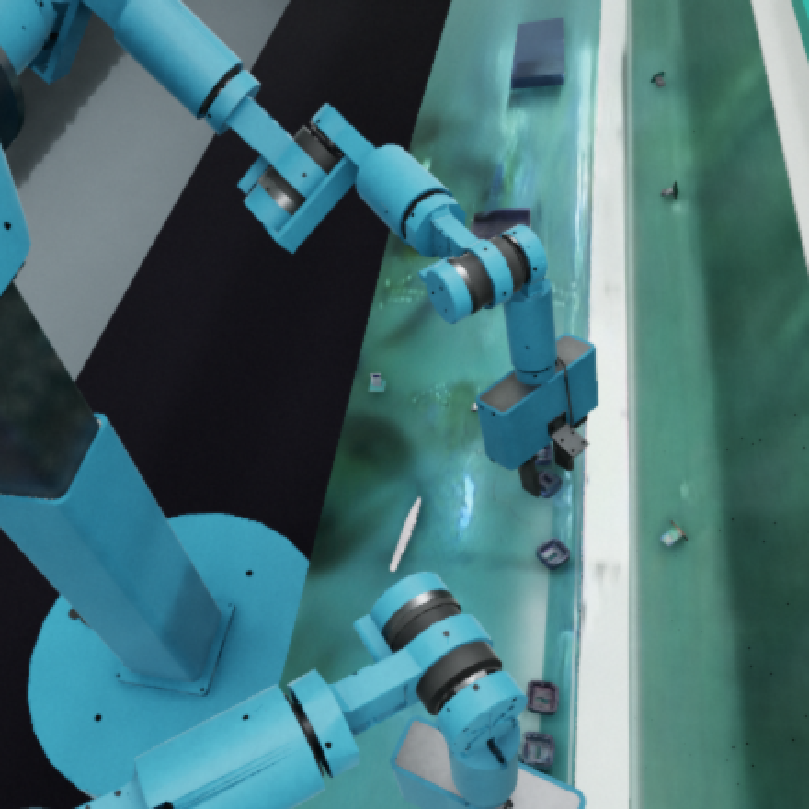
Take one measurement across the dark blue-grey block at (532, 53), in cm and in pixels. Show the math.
Actual size ≈ 9.7 cm
Edges: (515, 53), (564, 53)
Apparent size = 564 − 515 = 49 px
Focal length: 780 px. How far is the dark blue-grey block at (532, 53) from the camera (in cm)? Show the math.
Distance = focal length × actual size / apparent size = 780 × 9.7 / 49 = 154.4 cm
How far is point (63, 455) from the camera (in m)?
0.927
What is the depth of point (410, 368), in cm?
112.5
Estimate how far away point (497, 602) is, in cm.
87.7
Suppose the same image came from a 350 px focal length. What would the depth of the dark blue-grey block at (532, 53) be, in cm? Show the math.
Distance = focal length × actual size / apparent size = 350 × 9.7 / 49 = 69.3 cm
